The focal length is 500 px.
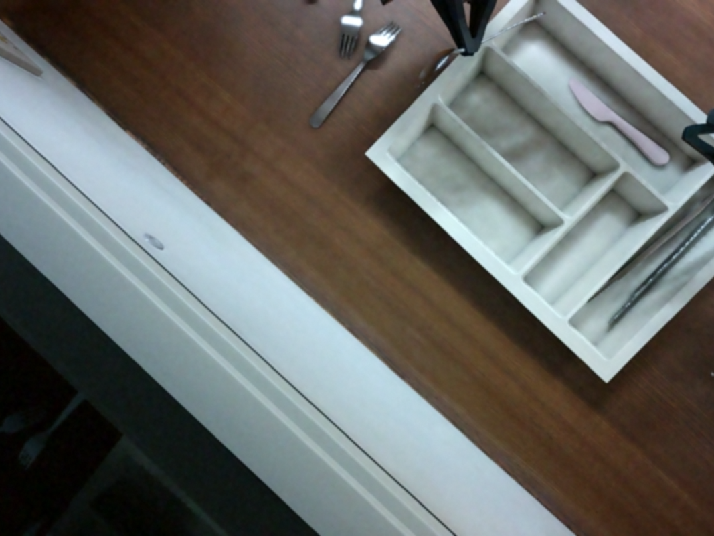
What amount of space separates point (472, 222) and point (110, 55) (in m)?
0.60

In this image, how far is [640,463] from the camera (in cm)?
67.8

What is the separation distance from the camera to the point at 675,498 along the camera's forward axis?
0.67 m

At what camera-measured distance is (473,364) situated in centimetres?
70.0

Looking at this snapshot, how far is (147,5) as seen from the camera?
29.64 inches

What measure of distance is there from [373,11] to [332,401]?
0.58 meters

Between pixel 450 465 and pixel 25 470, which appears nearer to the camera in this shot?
pixel 25 470

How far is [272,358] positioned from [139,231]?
150 millimetres

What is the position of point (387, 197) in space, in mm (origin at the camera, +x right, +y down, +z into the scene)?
(44, -102, 715)

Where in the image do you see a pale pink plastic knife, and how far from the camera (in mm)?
[660, 157], 672 mm

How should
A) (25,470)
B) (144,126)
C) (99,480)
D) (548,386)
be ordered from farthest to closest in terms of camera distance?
(144,126) → (548,386) → (99,480) → (25,470)

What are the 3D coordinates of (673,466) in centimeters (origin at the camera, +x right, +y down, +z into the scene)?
(43.2, 27.1, 67.4)

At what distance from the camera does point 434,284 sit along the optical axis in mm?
707

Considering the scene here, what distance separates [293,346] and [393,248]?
0.31 meters

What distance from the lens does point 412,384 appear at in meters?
0.71

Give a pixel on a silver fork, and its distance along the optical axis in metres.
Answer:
(377, 39), 0.701 metres

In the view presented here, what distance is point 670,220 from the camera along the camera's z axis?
67.7 centimetres

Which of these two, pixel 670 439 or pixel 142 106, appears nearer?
pixel 670 439

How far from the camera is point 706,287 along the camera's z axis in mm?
674
